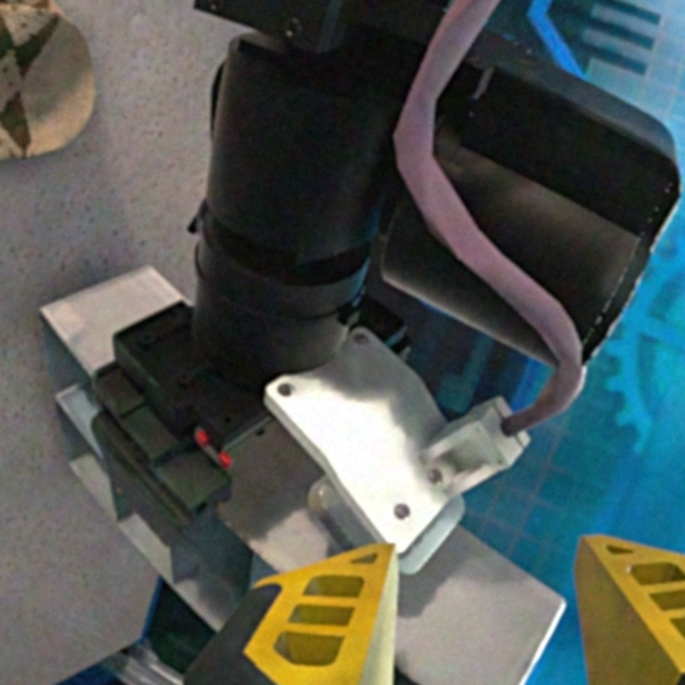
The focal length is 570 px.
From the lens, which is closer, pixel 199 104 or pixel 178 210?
pixel 199 104

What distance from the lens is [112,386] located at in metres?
0.202

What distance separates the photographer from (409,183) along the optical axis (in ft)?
0.352

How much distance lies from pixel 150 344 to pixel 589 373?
45.3cm

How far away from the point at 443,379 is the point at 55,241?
0.385 metres

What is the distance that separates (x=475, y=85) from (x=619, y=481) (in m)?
0.506

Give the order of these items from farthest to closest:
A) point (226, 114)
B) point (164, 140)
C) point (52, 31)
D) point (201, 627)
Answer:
point (201, 627)
point (164, 140)
point (52, 31)
point (226, 114)

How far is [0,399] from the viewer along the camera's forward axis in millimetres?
316

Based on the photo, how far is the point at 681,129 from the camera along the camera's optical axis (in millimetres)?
520

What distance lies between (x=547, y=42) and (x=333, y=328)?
22.50 inches

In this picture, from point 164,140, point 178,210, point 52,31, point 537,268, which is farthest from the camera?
point 178,210

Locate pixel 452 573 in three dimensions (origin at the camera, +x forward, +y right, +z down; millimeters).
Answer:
(237, 46, 104)

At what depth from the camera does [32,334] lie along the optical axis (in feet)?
1.068

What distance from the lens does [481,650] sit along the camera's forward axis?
0.210 metres

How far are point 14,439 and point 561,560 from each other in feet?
1.616

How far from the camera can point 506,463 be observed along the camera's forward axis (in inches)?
7.12

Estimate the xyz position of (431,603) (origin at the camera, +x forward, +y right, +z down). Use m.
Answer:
(0.224, 0.034, 0.112)

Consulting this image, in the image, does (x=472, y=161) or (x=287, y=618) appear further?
(x=472, y=161)

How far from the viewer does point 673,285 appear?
508 mm

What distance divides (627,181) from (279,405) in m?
0.124

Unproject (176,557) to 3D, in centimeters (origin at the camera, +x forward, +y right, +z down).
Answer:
(32.6, -10.5, 13.1)

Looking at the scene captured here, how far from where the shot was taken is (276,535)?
234mm
